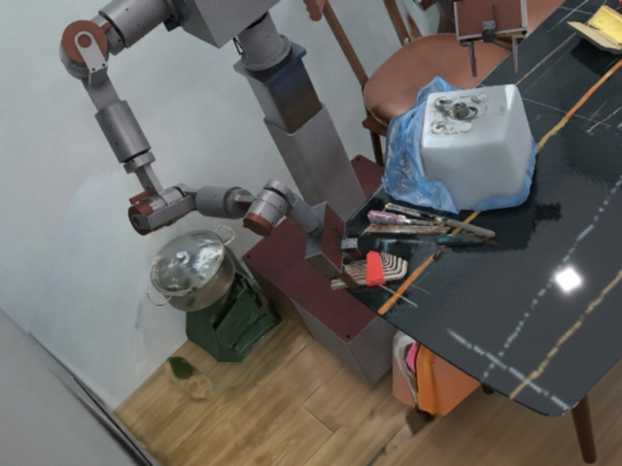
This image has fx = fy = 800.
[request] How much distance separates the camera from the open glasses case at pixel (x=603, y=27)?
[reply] About 2.14 m.
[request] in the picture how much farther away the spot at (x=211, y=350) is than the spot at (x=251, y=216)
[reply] About 1.29 m.
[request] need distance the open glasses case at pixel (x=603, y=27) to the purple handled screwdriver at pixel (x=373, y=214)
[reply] About 0.83 m.
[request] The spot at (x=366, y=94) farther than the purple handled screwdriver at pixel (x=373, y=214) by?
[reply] About 0.82 m.
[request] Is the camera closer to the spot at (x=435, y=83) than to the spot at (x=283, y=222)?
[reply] Yes.
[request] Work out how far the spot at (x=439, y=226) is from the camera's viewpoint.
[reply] About 1.88 m.
